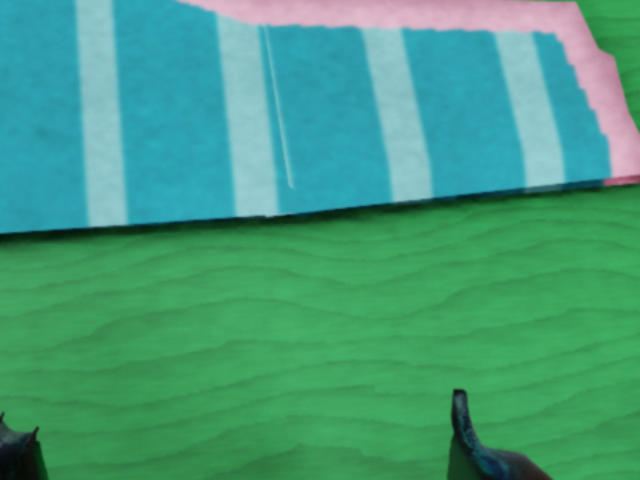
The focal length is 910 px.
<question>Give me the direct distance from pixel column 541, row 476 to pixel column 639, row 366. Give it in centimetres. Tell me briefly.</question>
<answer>Around 11.1 cm.</answer>
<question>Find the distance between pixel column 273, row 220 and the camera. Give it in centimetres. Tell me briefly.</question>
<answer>Approximately 17.0 cm.</answer>
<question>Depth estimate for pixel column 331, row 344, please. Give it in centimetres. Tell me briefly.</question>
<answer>It's about 16.5 cm away.</answer>
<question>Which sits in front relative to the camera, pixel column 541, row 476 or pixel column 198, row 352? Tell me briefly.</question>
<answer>Pixel column 541, row 476 is nearer.</answer>
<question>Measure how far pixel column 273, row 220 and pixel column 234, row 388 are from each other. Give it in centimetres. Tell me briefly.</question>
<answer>Close to 3.2 cm.</answer>
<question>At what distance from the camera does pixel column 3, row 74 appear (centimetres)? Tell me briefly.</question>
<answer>It's 16.1 cm away.</answer>
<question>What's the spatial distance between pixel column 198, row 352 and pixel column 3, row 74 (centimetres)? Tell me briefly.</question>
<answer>Approximately 6.1 cm.</answer>
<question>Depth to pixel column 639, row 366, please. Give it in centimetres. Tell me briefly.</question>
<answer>Roughly 17.3 cm.</answer>
